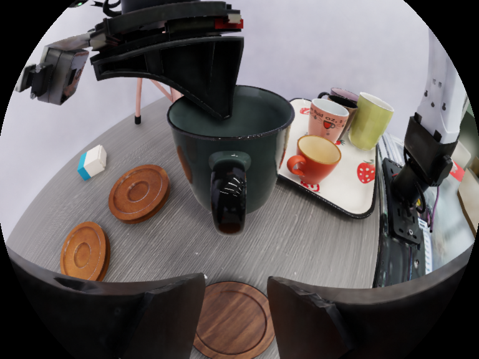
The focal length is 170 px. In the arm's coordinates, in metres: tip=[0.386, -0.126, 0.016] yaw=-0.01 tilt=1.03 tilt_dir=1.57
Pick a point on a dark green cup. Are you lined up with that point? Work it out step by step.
Dark green cup: at (233, 168)
Spot straight below the gripper: (237, 287)
Gap right in the picture ≈ 0.001 m
Gap up in the picture ≈ 0.037 m
Picture right, in the arm's axes = (cos(yaw), sin(yaw)) = (cos(-0.01), sin(-0.01)) = (1.000, -0.010)
Picture up, in the arm's axes = (-sin(yaw), cos(yaw)) = (0.010, 1.000)
Move = gap right × picture right + gap up × picture up = 0.001 × (1.000, -0.010) + 0.037 × (0.010, 1.000) = (0.001, 0.037) m
New position = tip + move = (0.386, -0.126) + (0.001, 0.037) = (0.387, -0.089) m
Distance to move = √(0.001² + 0.037²) = 0.037 m
Lined up (within 0.02 m)? 0.037 ≥ 0.02, so no
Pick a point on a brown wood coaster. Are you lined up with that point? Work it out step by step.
Brown wood coaster: at (143, 184)
Spot straight below the gripper: (237, 287)
Gap right in the picture ≈ -0.151 m
Gap up in the picture ≈ 0.138 m
Picture right, in the arm's axes = (cos(yaw), sin(yaw)) = (cos(-0.01), sin(-0.01)) = (1.000, -0.010)
Picture up, in the arm's axes = (-sin(yaw), cos(yaw)) = (0.010, 1.000)
Move = gap right × picture right + gap up × picture up = -0.151 × (1.000, -0.010) + 0.138 × (0.010, 1.000) = (-0.150, 0.140) m
New position = tip + move = (0.386, -0.126) + (-0.150, 0.140) = (0.236, 0.014) m
Distance to move = √((-0.150)² + 0.140²) = 0.205 m
Lined up (within 0.02 m)? 0.205 ≥ 0.02, so no
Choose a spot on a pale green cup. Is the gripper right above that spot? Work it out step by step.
Pale green cup: at (370, 122)
Spot straight below the gripper: (237, 287)
Gap right in the picture ≈ 0.257 m
Gap up in the picture ≈ 0.229 m
Picture right, in the arm's axes = (cos(yaw), sin(yaw)) = (cos(-0.01), sin(-0.01)) = (1.000, -0.010)
Picture up, in the arm's axes = (-sin(yaw), cos(yaw)) = (0.010, 1.000)
Move = gap right × picture right + gap up × picture up = 0.257 × (1.000, -0.010) + 0.229 × (0.010, 1.000) = (0.259, 0.226) m
New position = tip + move = (0.386, -0.126) + (0.259, 0.226) = (0.645, 0.100) m
Distance to move = √(0.259² + 0.226²) = 0.344 m
Lined up (within 0.02 m)? 0.344 ≥ 0.02, so no
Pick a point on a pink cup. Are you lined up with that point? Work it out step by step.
Pink cup: at (324, 118)
Spot straight below the gripper: (237, 287)
Gap right in the picture ≈ 0.135 m
Gap up in the picture ≈ 0.206 m
Picture right, in the arm's axes = (cos(yaw), sin(yaw)) = (cos(-0.01), sin(-0.01)) = (1.000, -0.010)
Picture up, in the arm's axes = (-sin(yaw), cos(yaw)) = (0.010, 1.000)
Move = gap right × picture right + gap up × picture up = 0.135 × (1.000, -0.010) + 0.206 × (0.010, 1.000) = (0.137, 0.205) m
New position = tip + move = (0.386, -0.126) + (0.137, 0.205) = (0.523, 0.079) m
Distance to move = √(0.137² + 0.205²) = 0.247 m
Lined up (within 0.02 m)? 0.247 ≥ 0.02, so no
